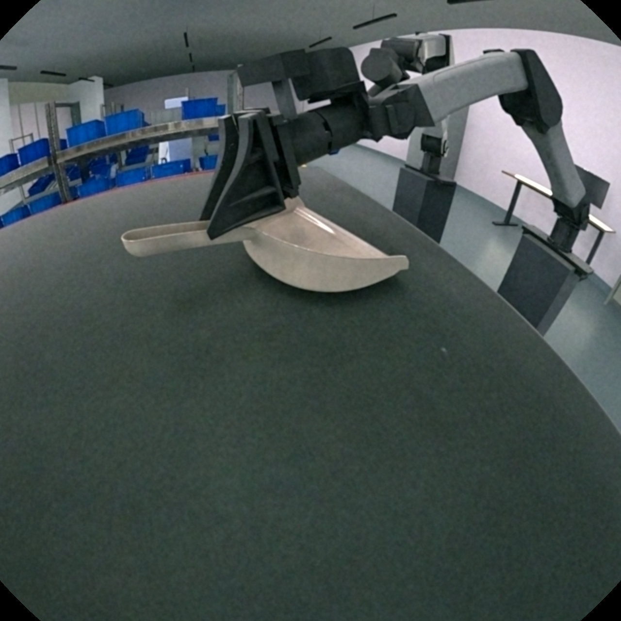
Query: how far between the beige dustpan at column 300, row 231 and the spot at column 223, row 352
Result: 0.222 m.
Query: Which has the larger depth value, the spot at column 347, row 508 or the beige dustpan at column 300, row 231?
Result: The beige dustpan at column 300, row 231.
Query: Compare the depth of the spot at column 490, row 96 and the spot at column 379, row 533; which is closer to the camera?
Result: The spot at column 379, row 533.
